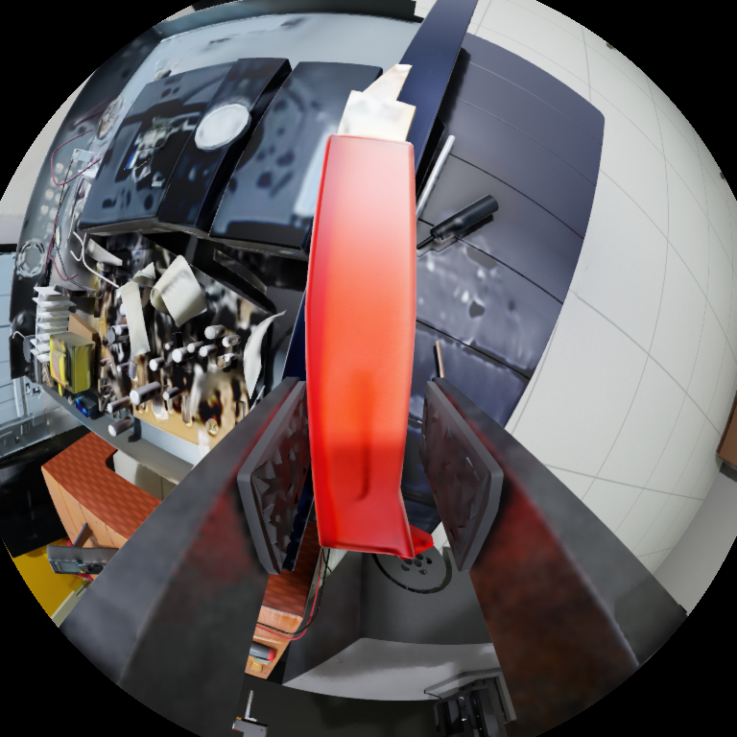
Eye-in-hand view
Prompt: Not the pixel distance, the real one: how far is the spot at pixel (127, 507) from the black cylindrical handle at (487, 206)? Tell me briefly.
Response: About 52.1 cm apart.

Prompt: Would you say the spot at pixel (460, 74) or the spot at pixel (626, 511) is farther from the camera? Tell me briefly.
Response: Looks like the spot at pixel (626, 511).

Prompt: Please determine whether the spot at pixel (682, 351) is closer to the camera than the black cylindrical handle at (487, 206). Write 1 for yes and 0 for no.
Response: 0

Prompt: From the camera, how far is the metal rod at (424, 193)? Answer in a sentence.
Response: I'd say 14.2 cm.

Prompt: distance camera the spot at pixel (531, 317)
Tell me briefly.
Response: Approximately 16.2 cm.

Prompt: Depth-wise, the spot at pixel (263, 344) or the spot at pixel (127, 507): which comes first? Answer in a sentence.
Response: The spot at pixel (263, 344) is closest.

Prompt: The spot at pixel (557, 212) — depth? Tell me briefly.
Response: Close to 14.6 cm.

